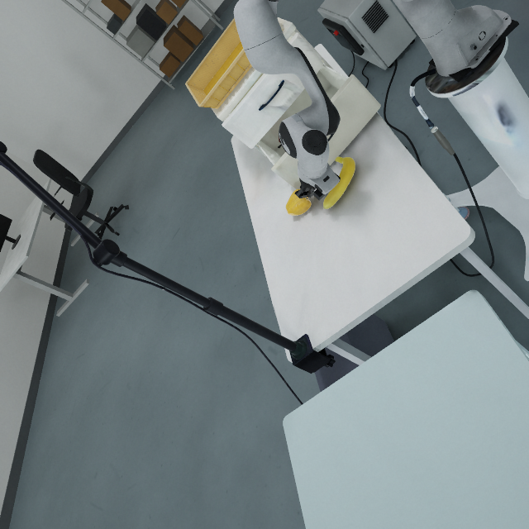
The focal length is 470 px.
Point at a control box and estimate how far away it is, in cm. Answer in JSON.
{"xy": [378, 28], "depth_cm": 275.4}
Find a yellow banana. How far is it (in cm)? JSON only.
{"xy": [346, 177], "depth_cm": 148.1}
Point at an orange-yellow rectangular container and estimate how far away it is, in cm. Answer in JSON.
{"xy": [235, 64], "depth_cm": 159.7}
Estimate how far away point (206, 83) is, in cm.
187.7
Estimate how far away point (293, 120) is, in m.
1.321
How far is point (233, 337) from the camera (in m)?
2.866
